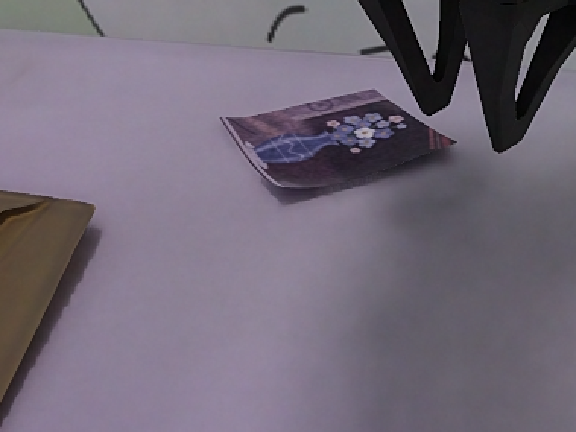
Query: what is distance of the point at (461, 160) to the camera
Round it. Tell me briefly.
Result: Around 33 centimetres.
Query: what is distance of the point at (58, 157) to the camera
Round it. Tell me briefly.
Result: Around 34 centimetres.
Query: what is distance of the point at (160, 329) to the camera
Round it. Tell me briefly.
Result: Around 25 centimetres.
